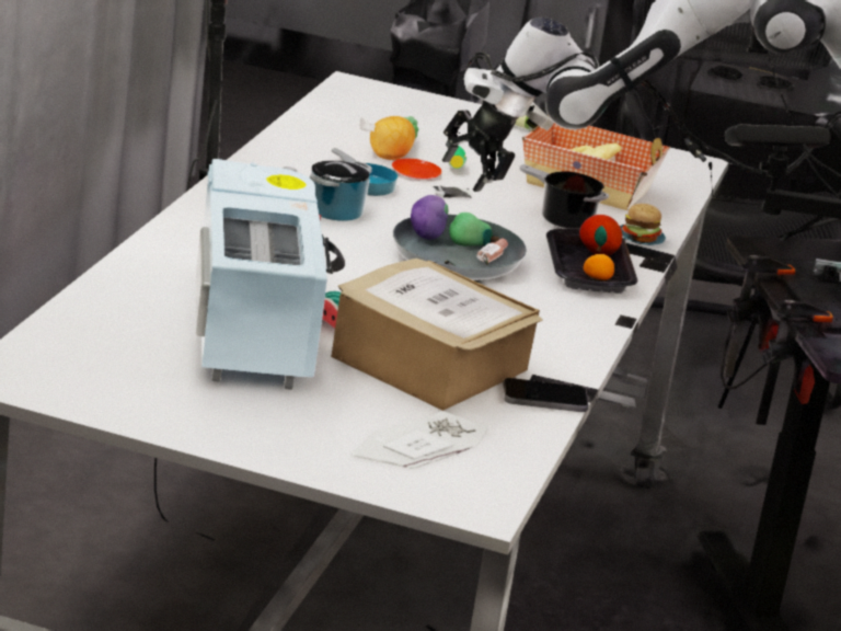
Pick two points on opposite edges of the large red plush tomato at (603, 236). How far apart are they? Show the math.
Real size ~ 7.9 cm
Edge pixels: (586, 220), (616, 249)
Apparent size = sqrt((616 - 586)**2 + (249 - 220)**2) = 42 px
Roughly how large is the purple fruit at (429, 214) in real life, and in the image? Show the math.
Real size ~ 8.4 cm
Edge pixels: (429, 194), (429, 239)
Apparent size = 239 - 194 = 45 px
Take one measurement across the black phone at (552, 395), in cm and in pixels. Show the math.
Real size ~ 14.0 cm
Edge pixels: (502, 389), (587, 400)
Apparent size = sqrt((587 - 502)**2 + (400 - 389)**2) = 86 px
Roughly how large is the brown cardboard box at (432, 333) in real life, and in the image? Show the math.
Real size ~ 33.2 cm
Edge pixels: (340, 292), (520, 373)
Apparent size = sqrt((520 - 340)**2 + (373 - 292)**2) = 197 px
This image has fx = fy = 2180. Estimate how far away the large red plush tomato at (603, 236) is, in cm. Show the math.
Distance = focal length * real size / apparent size = 2180 * 7.9 / 42 = 410.0 cm
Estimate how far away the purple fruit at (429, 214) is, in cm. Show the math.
Distance = focal length * real size / apparent size = 2180 * 8.4 / 45 = 406.9 cm
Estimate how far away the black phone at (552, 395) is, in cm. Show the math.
Distance = focal length * real size / apparent size = 2180 * 14.0 / 86 = 354.9 cm
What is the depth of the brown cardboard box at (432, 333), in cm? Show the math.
Distance = focal length * real size / apparent size = 2180 * 33.2 / 197 = 367.4 cm
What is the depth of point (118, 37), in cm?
510.9
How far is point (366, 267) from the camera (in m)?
3.96
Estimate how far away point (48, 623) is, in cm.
414.4
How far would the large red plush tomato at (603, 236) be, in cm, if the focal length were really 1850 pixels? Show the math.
Distance = focal length * real size / apparent size = 1850 * 7.9 / 42 = 348.0 cm
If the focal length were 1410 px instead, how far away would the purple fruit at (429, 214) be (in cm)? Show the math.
Distance = focal length * real size / apparent size = 1410 * 8.4 / 45 = 263.2 cm
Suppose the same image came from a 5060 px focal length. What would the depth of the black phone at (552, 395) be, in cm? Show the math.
Distance = focal length * real size / apparent size = 5060 * 14.0 / 86 = 823.7 cm
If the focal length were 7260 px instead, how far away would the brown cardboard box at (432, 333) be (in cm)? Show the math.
Distance = focal length * real size / apparent size = 7260 * 33.2 / 197 = 1223.5 cm
